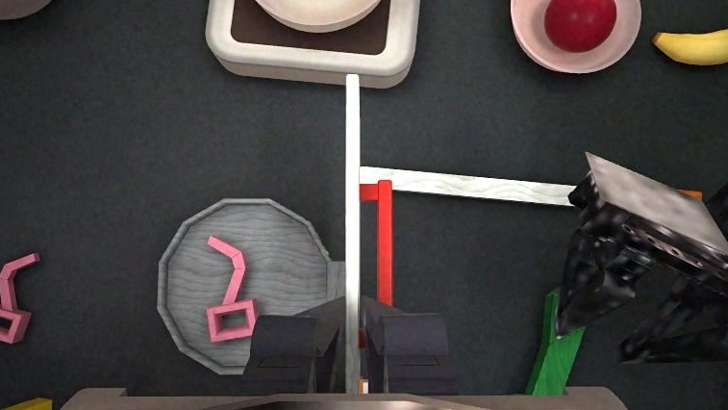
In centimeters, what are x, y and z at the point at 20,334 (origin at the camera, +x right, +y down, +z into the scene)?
(-25.9, 9.8, 34.9)

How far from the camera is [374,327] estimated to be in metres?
0.166

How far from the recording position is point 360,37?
34.9 centimetres

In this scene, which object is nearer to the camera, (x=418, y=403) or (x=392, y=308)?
(x=418, y=403)

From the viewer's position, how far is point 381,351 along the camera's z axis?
154mm

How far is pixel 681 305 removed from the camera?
0.290 metres

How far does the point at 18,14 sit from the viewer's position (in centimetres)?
36.1

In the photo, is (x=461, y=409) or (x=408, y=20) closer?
(x=461, y=409)

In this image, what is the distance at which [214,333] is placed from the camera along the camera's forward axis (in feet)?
0.950

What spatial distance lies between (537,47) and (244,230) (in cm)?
27.5

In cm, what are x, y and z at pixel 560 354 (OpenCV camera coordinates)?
(14.4, 11.0, 34.1)

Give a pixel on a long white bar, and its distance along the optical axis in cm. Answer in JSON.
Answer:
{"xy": [533, 189], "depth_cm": 36.2}

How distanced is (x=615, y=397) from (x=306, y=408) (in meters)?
0.083

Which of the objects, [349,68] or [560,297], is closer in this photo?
[560,297]

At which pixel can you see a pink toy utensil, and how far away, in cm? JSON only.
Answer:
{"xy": [237, 259], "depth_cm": 29.6}

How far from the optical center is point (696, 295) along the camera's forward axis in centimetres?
29.3

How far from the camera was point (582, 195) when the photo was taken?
0.835 ft

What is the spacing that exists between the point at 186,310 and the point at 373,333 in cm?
18.1

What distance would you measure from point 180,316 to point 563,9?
0.346 meters

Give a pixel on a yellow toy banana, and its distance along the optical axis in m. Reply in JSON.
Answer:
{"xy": [681, 49], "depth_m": 0.367}
